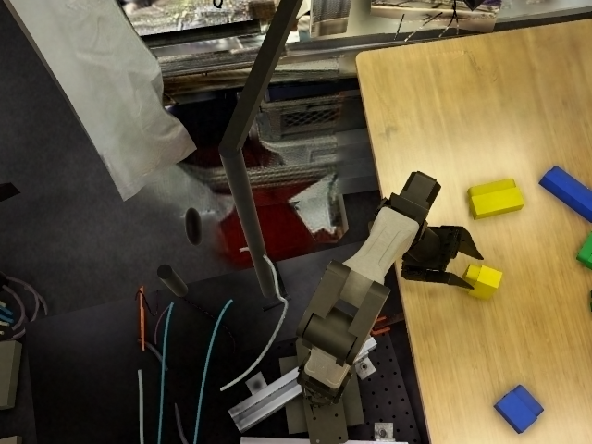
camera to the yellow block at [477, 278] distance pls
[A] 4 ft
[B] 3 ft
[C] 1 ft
[A]
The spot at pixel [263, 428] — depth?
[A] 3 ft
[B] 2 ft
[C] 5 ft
[C]
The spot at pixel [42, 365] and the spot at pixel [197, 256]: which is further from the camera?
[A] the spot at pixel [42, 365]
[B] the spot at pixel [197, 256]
[B]
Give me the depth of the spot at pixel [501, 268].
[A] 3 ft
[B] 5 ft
[B]
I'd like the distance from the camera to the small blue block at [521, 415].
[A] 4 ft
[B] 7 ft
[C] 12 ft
[A]
